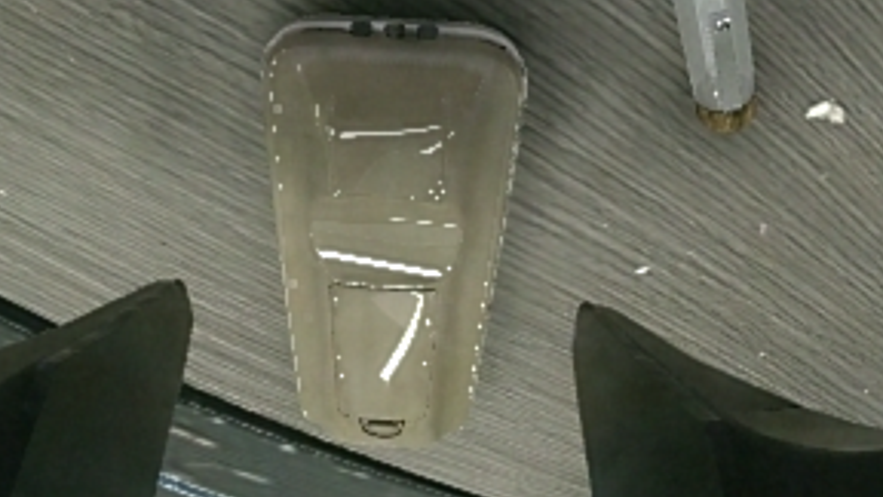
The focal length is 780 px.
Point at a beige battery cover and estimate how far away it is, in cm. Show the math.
Location: (393, 326)
Edge pixels: (334, 354), (432, 360)
Apparent span = √((432 − 334)² + (360 − 354)²) = 98 px
True span ≈ 2.4 cm
Distance from the camera = focal length × true span / apparent span = 780 × 2.4 / 98 = 19.1 cm
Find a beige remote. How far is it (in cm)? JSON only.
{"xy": [357, 154], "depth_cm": 14.3}
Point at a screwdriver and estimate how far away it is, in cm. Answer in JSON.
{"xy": [706, 4], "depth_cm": 13.0}
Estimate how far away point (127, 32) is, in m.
0.150
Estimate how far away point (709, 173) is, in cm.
17.3
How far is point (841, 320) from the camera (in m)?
0.210
